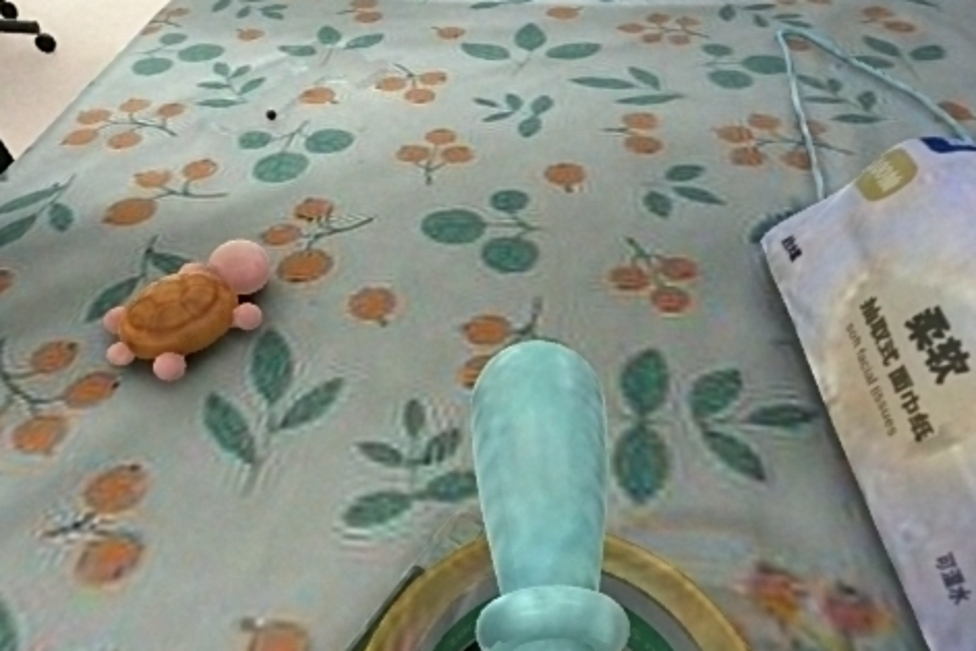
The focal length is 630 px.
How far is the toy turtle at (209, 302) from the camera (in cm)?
28.3
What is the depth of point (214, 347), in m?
0.301
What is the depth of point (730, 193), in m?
0.374
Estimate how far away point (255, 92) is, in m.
0.458
